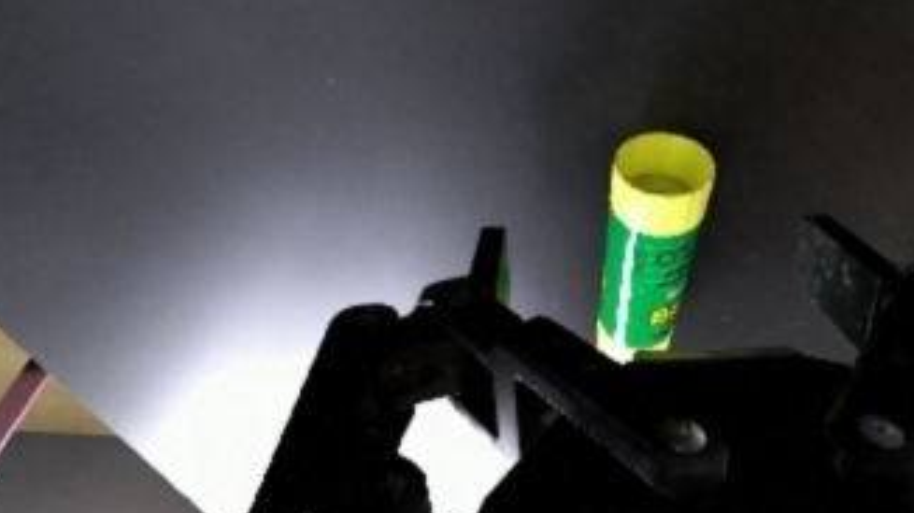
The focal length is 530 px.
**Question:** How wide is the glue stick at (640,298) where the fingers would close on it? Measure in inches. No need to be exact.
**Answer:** 1

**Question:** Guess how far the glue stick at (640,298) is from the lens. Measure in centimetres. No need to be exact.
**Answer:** 18

